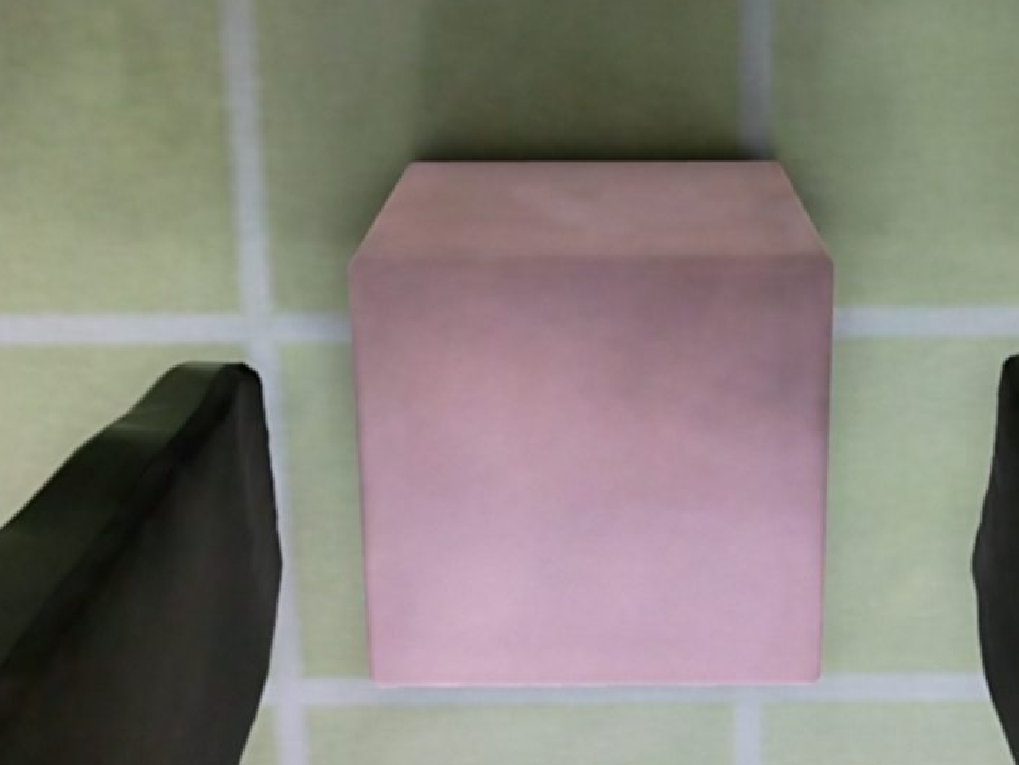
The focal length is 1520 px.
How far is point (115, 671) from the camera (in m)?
0.09
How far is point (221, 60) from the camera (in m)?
0.14
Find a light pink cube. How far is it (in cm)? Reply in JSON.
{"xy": [545, 335], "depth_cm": 11.0}
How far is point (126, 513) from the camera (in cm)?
9.0
